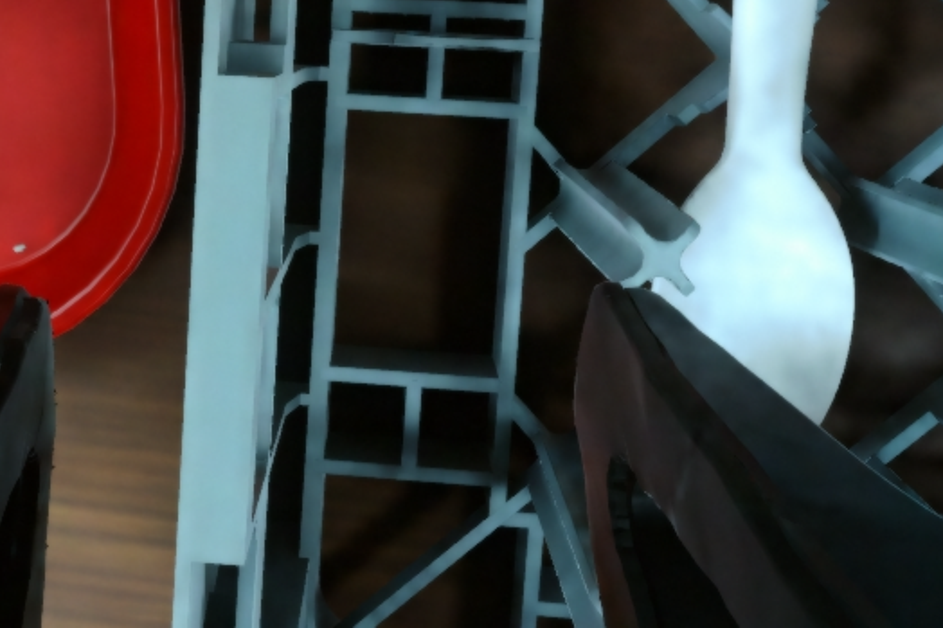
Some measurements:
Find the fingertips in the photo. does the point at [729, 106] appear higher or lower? higher
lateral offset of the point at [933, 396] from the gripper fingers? right 12.1 cm
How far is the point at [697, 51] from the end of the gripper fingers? about 18.9 cm
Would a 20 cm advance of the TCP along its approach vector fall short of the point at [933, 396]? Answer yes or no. no
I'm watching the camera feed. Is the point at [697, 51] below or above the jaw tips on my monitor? above
